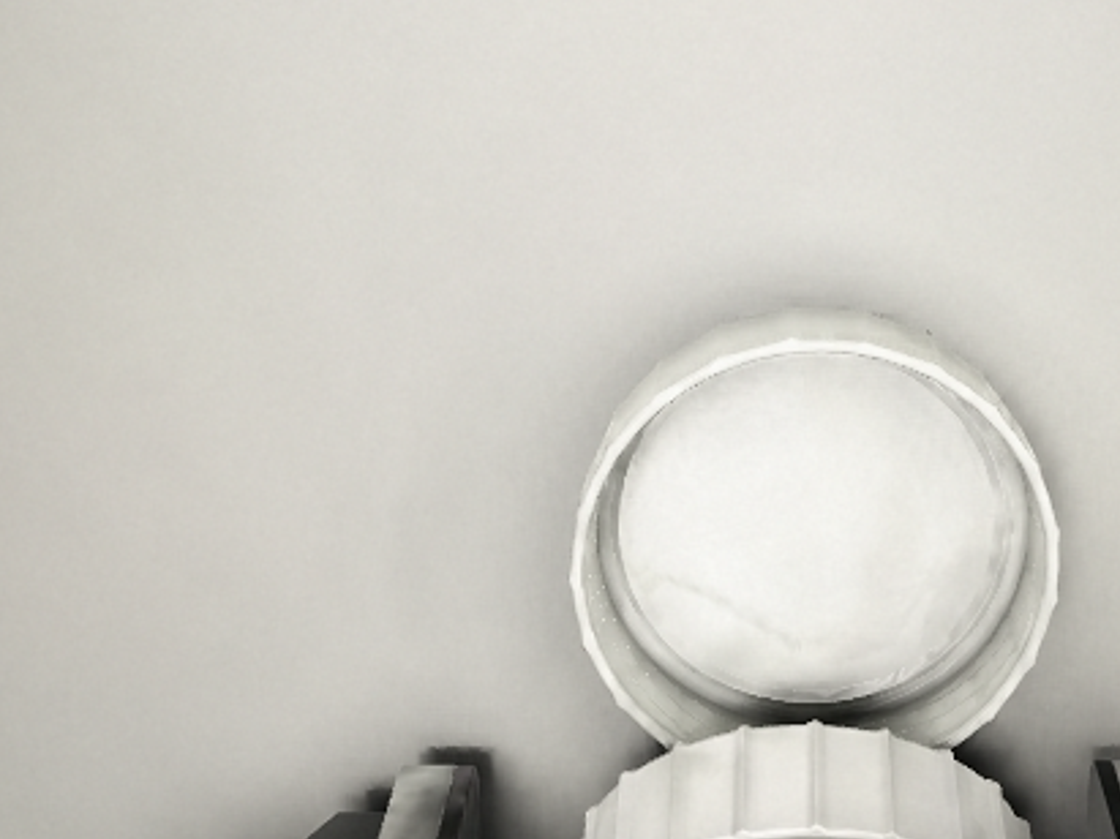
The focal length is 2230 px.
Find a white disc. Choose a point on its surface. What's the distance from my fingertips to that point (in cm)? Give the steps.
Where the fingertips would meet: at (788, 835), depth ≈ 20.1 cm
White disc: at (873, 584), depth ≈ 19.4 cm
Forward = object depth - fingertip depth = 19.4 - 20.1 = -0.7 cm
Right of the fingertips ≈ 0.7 cm
Down from the fingertips ≈ -2.4 cm
Distance = √(forward² + right² + down²) = √((-0.7)² + 0.7² + (-2.4)²) = 2.6 cm
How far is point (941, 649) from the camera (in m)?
0.196
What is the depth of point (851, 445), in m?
0.191
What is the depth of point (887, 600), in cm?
19.5
